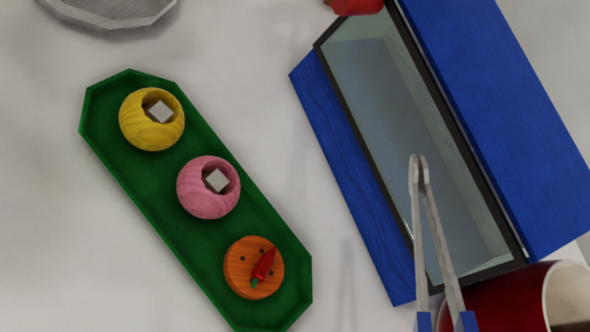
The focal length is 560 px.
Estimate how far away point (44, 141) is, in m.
0.299
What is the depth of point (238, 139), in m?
0.364
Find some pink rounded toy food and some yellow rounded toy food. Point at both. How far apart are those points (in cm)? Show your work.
Pink rounded toy food: pixel (191, 193), depth ~ 30.2 cm
Yellow rounded toy food: pixel (138, 134), depth ~ 30.2 cm
Gap across the image ~ 4.3 cm
Depth gap = 30.2 - 30.2 = 0.0 cm
Distance = sqrt(gap across the image**2 + depth gap**2) = sqrt(4.3**2 + 0.0**2) = 4.3 cm
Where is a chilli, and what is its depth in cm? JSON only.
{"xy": [262, 268], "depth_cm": 31.2}
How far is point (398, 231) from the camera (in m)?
0.353
